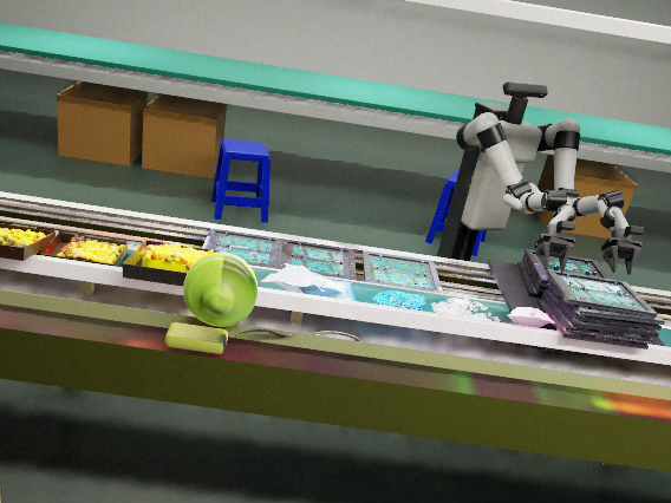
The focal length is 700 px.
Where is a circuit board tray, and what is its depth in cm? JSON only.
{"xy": [578, 291], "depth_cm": 212.8}
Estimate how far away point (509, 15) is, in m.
1.85
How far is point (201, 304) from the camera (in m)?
1.76
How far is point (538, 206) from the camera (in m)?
2.24
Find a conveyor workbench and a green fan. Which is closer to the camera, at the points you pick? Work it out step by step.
Conveyor workbench: pixel (180, 221), depth ≈ 251.0 cm
Green fan: pixel (217, 298), depth ≈ 171.9 cm
Comparison: 171.9 < 251.0
Answer: green fan
